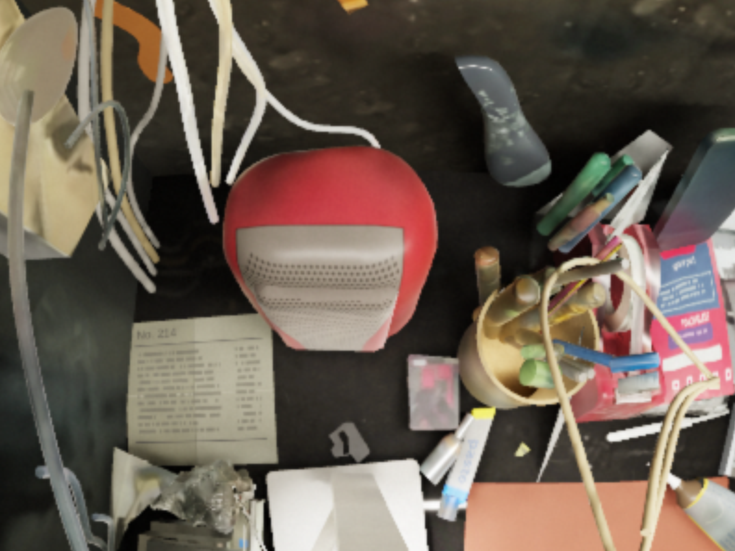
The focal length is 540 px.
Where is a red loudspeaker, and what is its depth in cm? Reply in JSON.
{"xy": [318, 260], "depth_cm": 28.9}
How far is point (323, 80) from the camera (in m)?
0.351
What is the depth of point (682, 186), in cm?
31.5
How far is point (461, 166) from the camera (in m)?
0.474
